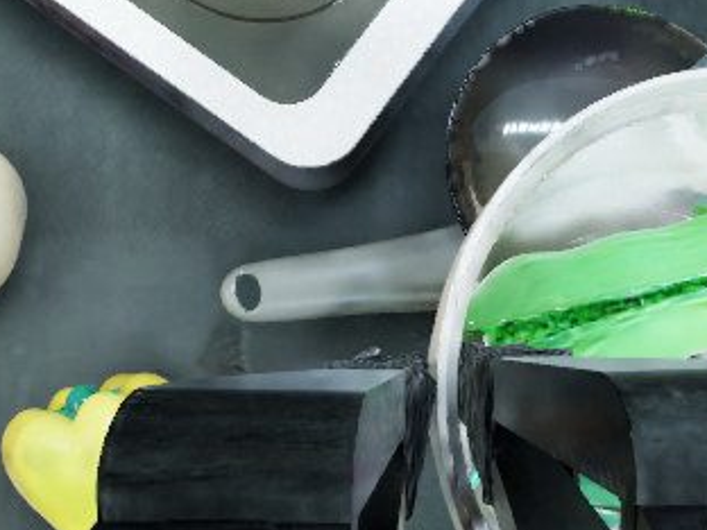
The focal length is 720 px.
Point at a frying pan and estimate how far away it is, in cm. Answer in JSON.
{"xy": [293, 284], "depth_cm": 22.6}
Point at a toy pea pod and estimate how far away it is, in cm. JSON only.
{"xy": [522, 281], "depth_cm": 15.2}
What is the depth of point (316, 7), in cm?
24.4
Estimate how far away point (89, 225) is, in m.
0.257
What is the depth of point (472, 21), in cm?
28.6
